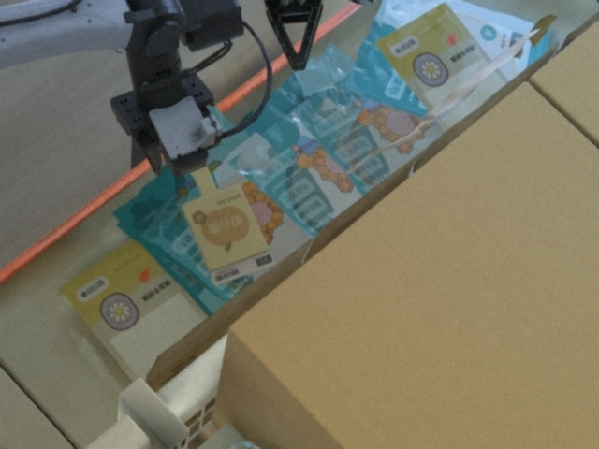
<question>Estimate how far from the lens the teal packet at (170, 194) is.</question>
<answer>approximately 2.08 metres</answer>
<question>Estimate how far from the lens the cream paddle mirror at (222, 221) is.</question>
<answer>approximately 2.05 metres</answer>
<question>Estimate how far from the lens pixel (348, 360) is.</question>
<answer>approximately 1.45 metres</answer>
<question>Estimate how far from the lens pixel (474, 39) is.</question>
<answer>approximately 2.20 metres</answer>
<question>Estimate how far from the lens pixel (293, 379) is.</question>
<answer>approximately 1.44 metres</answer>
